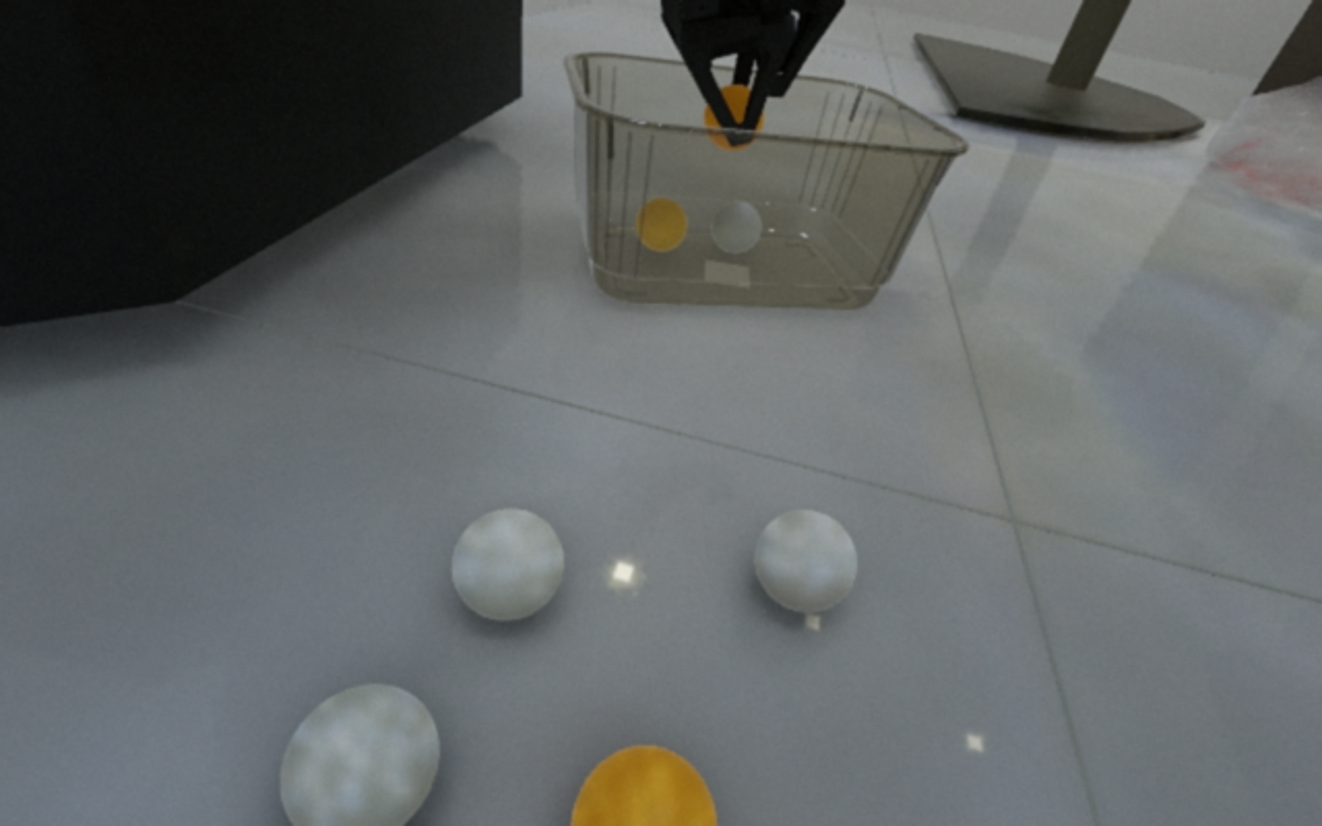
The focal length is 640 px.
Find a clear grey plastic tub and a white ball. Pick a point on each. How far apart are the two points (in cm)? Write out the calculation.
Clear grey plastic tub: at (796, 221), depth ≈ 41.1 cm
White ball: at (796, 573), depth ≈ 24.3 cm
Difference across the image ≈ 18.6 cm
Depth difference = 41.1 - 24.3 = 16.8 cm
Distance = √(difference across the image² + depth difference²) = √(18.6² + 16.8²) = 25.1 cm
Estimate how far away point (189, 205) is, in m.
0.308
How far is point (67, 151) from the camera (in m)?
0.260
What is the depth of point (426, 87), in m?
0.496
